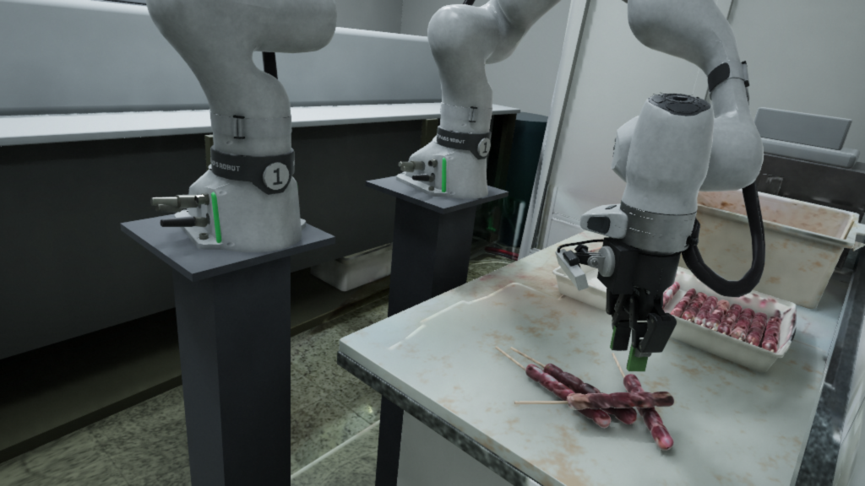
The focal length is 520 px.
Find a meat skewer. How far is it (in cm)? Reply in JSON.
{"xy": [654, 399], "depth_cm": 71.6}
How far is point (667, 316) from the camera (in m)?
0.642
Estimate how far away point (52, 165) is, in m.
1.500
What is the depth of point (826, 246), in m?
1.103
